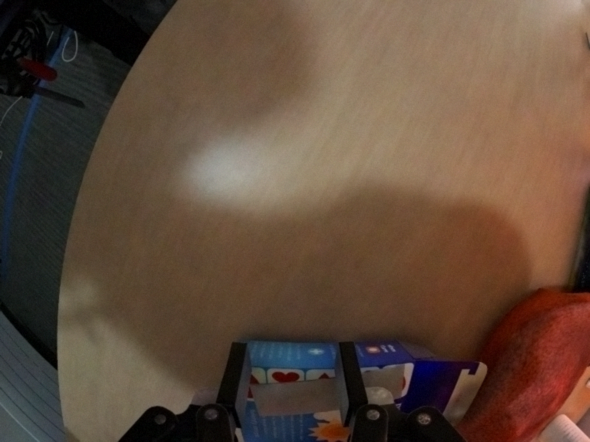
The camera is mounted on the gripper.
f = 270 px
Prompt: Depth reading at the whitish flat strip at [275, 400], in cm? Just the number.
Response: 12.4

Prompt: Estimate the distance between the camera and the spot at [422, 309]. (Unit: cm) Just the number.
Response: 15.3

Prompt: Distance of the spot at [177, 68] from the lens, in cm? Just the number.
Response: 13.2

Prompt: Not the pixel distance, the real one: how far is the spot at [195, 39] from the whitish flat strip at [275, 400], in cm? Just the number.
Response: 21.7

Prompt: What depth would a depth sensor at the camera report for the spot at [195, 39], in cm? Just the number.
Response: 12.9

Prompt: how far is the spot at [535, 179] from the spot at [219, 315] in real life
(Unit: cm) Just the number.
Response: 24.4

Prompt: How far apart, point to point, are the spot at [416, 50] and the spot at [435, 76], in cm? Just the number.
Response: 2.0

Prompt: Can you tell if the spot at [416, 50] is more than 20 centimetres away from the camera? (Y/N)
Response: N

